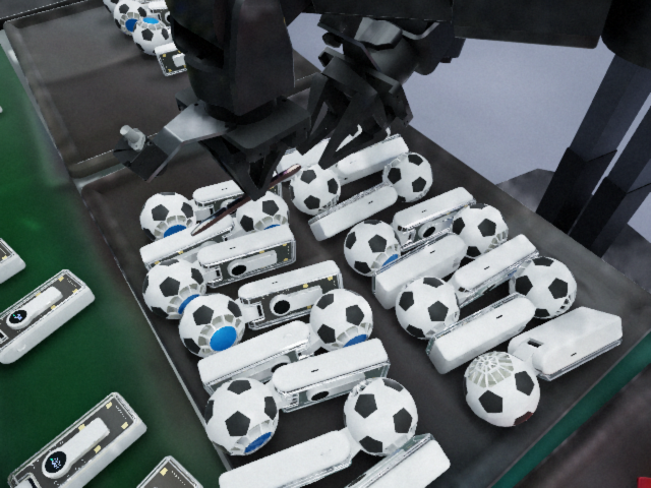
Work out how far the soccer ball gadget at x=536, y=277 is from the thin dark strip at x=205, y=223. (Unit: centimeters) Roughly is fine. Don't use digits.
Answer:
Thirty-three centimetres
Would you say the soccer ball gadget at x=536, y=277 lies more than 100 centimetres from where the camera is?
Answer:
Nope
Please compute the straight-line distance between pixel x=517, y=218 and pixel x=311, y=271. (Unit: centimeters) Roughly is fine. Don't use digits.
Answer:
Twenty-eight centimetres
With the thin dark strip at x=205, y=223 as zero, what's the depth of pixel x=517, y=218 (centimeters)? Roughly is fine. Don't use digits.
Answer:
Sixteen centimetres
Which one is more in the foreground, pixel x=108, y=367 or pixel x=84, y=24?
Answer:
Pixel x=108, y=367
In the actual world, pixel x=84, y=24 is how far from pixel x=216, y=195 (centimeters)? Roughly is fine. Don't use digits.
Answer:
Sixty-six centimetres
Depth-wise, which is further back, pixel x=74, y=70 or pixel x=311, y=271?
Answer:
Pixel x=74, y=70
